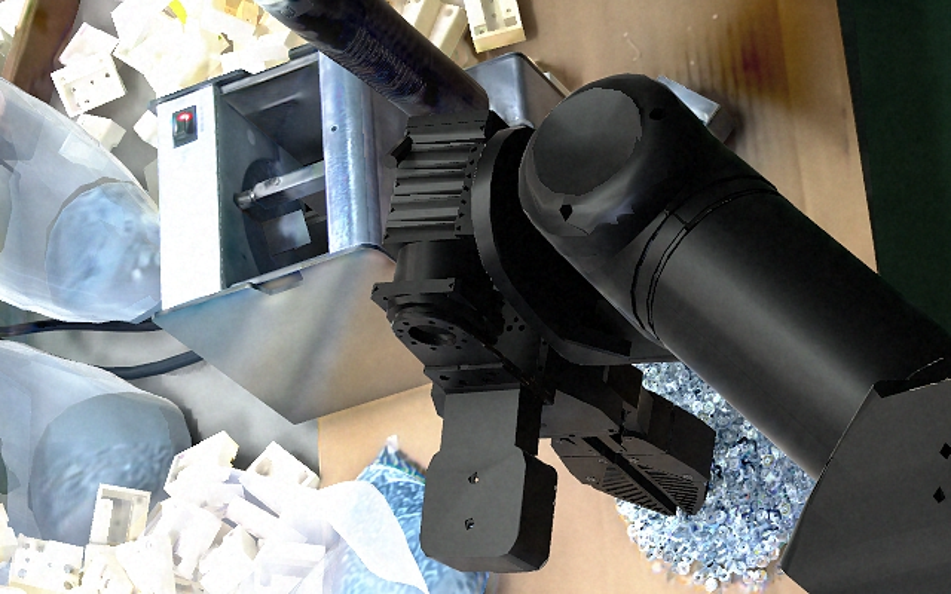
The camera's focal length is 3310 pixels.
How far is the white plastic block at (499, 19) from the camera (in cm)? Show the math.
True span ≈ 2.8 cm
Edge pixels: (469, 27), (519, 15)
Apparent span = √((519 − 469)² + (27 − 15)²) = 51 px
Distance from the camera = focal length × true span / apparent span = 3310 × 2.8 / 51 = 181.7 cm
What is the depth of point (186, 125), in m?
1.67
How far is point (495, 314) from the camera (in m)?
1.36
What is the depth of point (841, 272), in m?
1.24
